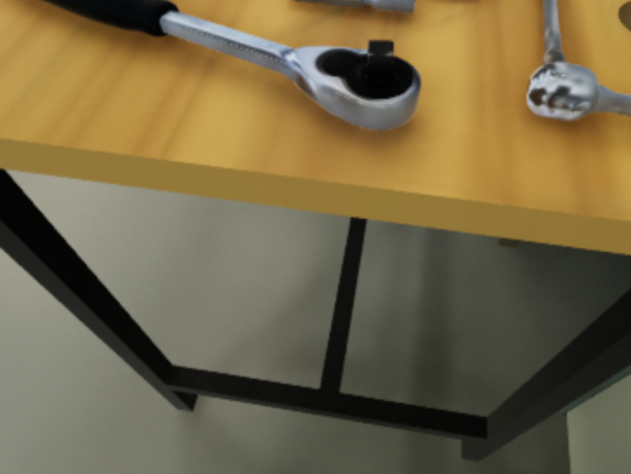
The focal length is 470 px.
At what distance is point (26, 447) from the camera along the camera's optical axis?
868mm

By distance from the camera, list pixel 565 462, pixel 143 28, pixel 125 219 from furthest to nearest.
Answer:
1. pixel 125 219
2. pixel 565 462
3. pixel 143 28

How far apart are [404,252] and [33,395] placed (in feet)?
2.508

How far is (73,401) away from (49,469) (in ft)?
0.356

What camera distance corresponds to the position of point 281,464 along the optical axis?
832mm

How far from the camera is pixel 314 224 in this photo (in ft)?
3.595

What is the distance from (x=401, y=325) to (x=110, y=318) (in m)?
0.575

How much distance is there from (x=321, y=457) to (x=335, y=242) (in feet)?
1.428

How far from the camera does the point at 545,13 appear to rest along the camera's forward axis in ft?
0.862

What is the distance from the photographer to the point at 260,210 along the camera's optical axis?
1123mm

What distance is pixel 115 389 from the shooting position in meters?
0.914

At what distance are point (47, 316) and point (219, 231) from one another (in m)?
0.374

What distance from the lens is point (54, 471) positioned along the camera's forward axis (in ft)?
2.773

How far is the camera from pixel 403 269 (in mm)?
1024

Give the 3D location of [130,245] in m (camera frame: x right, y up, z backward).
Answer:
(-0.406, -0.017, -1.083)

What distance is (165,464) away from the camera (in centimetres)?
84.2

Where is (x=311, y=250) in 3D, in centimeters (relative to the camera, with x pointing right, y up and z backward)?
(-0.7, -3.0, -105.8)

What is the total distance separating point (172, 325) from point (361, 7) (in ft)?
2.695

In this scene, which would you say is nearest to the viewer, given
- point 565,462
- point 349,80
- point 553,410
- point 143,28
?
point 349,80

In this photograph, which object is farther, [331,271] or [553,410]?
[331,271]

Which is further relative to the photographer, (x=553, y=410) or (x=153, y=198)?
(x=153, y=198)

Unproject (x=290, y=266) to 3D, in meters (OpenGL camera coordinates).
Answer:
(-0.052, -0.063, -1.039)

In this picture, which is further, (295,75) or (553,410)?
(553,410)
